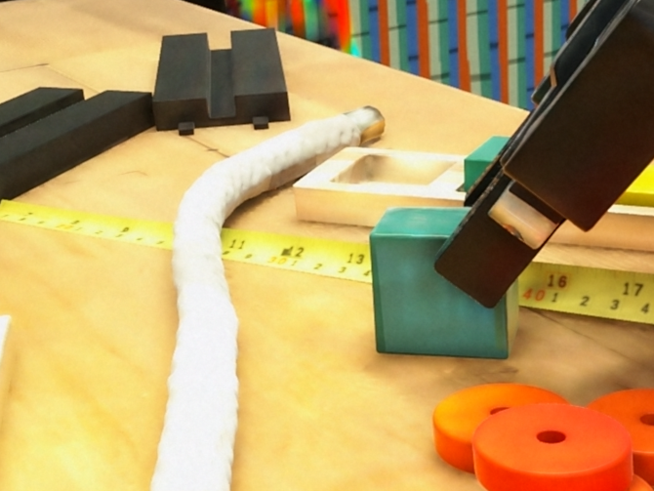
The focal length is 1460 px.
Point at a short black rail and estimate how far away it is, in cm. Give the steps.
Pixel: (228, 93)
Endpoints: (154, 87), (284, 77)
Size in pixels = sqrt((284 - 154)^2 + (87 - 77)^2) = 130 px
True size: about 6.3 cm
Depth = focal length * true size / size in pixels = 1460 * 6.3 / 130 = 70.8 cm
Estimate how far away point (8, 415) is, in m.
0.41
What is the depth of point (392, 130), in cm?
66.3
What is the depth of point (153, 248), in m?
0.54
